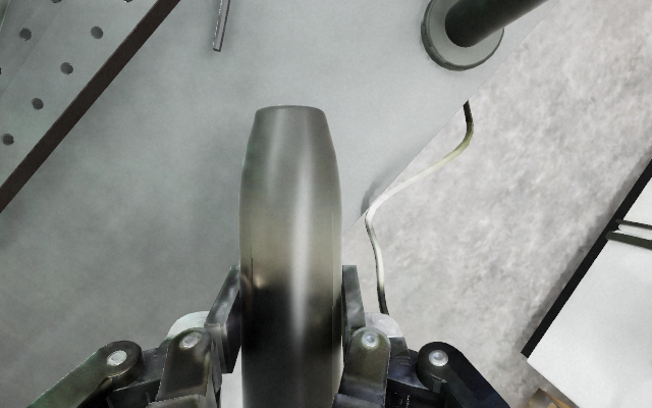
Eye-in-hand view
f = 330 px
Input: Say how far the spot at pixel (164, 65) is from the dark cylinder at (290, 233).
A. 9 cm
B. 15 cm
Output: B
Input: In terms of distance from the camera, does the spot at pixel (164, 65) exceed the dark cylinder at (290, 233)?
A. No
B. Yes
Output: B
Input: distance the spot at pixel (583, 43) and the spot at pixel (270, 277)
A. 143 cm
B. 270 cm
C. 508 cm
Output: A
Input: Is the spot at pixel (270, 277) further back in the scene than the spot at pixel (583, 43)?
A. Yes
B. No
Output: B
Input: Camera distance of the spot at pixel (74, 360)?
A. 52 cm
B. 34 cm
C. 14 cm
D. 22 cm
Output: D
